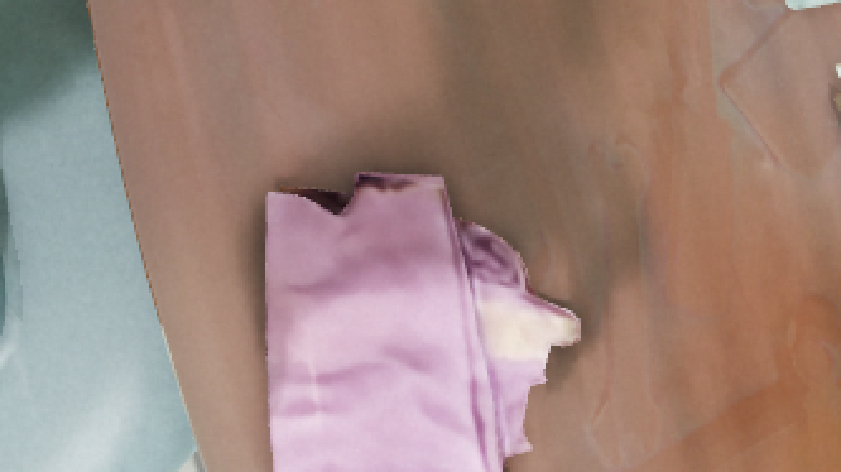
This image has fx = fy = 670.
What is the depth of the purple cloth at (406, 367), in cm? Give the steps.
Actual size ≈ 10.7 cm
Endpoints: (267, 367), (544, 367)
Size in pixels = 544 − 267 = 277 px
Depth = focal length × actual size ÷ size in pixels = 670 × 10.7 ÷ 277 = 25.9 cm
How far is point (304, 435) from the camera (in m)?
0.248
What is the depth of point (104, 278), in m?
0.445
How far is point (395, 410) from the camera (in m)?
0.246
